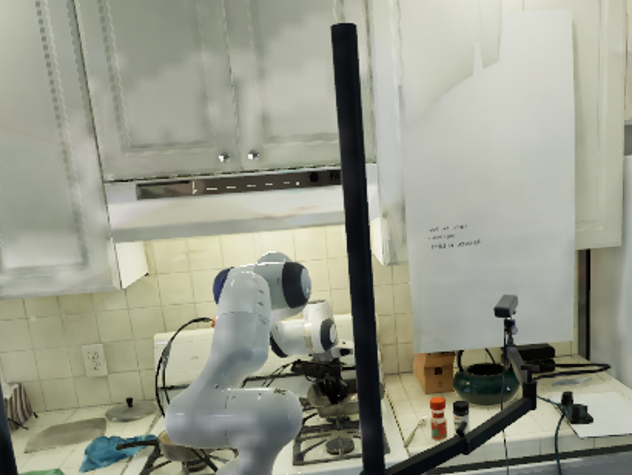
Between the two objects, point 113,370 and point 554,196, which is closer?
point 554,196

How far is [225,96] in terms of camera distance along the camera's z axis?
1744 millimetres

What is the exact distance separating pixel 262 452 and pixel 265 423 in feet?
0.20

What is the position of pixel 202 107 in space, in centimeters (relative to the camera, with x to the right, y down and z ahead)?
(-30.3, -35.1, 174.8)

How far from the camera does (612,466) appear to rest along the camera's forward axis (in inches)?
58.62

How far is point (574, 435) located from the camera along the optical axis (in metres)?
1.53

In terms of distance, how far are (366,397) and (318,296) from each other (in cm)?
130.4

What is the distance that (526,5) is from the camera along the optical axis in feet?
5.67

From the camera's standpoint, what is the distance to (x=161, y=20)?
172.2 centimetres

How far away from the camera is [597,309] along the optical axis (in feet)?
6.61

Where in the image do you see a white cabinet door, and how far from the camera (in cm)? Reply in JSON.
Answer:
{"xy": [179, 19], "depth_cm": 172.2}

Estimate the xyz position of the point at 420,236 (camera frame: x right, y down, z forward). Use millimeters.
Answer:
(312, 1, 1764)

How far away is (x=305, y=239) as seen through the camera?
209.5 cm

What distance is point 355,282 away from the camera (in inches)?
31.43

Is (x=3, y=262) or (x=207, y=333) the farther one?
(x=207, y=333)

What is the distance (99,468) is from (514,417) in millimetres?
1169

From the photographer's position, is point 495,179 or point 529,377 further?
point 495,179

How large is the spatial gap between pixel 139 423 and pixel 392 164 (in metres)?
1.15
